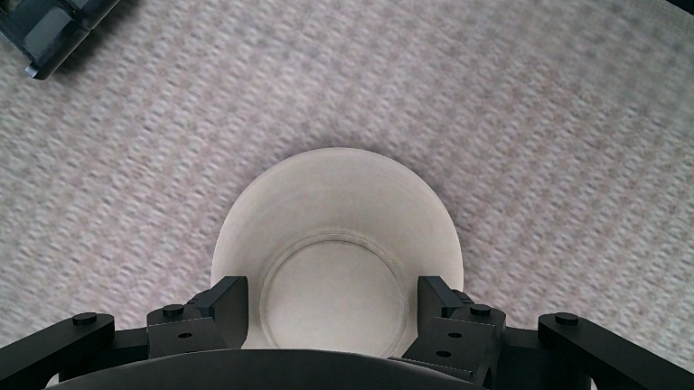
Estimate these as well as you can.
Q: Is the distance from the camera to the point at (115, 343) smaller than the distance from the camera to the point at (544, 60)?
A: yes
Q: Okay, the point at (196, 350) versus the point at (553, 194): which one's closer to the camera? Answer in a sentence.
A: The point at (196, 350) is closer to the camera.
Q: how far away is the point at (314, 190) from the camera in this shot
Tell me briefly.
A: 0.161 meters.
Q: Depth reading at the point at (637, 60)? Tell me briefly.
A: Looks like 0.205 meters.
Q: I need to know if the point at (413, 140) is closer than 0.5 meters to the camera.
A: yes
